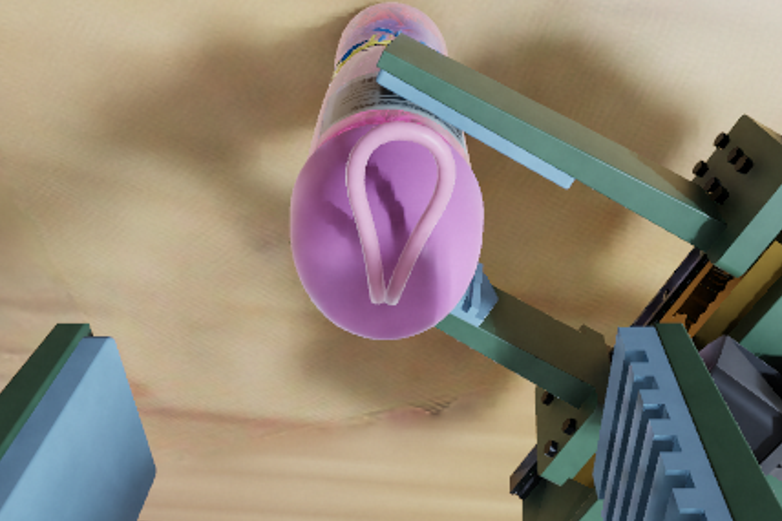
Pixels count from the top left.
Lining my fingers up with the purple bottle cap at (364, 209) takes a sideways move of 0.3 cm to the left.
Distance from the fingertips to the surface at (439, 161): 3.5 cm.
